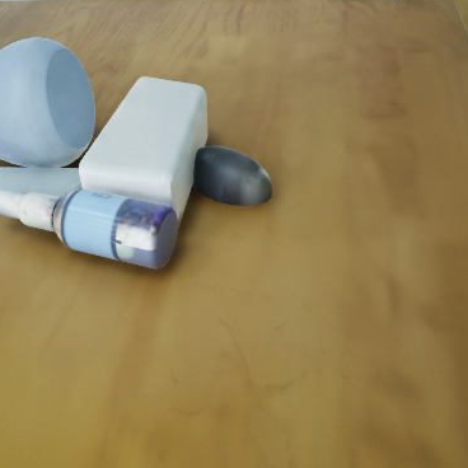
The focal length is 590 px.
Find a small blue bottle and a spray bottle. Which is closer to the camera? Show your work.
Small blue bottle: pixel (134, 239), depth ≈ 33.1 cm
Spray bottle: pixel (17, 126), depth ≈ 39.1 cm
Depths: 33.1 < 39.1
Answer: small blue bottle
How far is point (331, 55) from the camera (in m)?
0.573
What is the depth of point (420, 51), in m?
0.569
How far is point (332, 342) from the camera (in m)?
0.300
